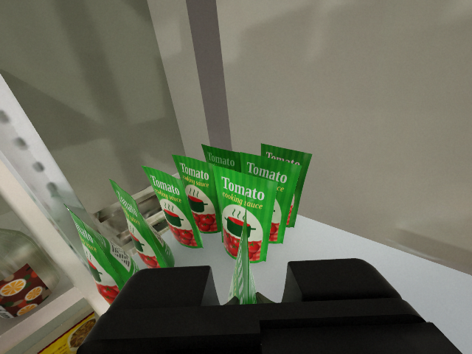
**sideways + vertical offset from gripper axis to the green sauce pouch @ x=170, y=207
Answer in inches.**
The gripper should go 4.7 inches left and 0.7 inches down.

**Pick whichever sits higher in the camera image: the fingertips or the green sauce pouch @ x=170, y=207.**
In the camera image, the green sauce pouch @ x=170, y=207 appears higher than the fingertips.

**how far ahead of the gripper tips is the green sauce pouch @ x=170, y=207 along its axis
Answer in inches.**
Around 7.1 inches forward.

